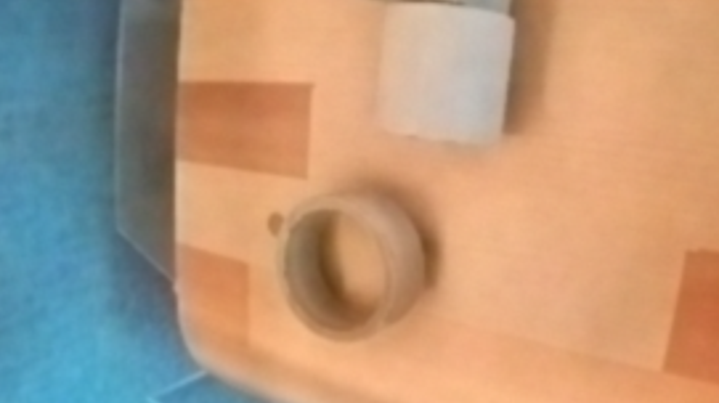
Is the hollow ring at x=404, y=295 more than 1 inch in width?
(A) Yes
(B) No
(A) Yes
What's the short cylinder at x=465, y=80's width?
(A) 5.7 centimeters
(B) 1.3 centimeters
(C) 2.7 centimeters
(C) 2.7 centimeters
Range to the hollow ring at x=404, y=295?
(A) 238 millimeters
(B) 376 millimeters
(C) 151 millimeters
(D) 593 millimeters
(C) 151 millimeters
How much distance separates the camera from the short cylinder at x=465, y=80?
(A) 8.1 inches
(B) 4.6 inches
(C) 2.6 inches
(B) 4.6 inches
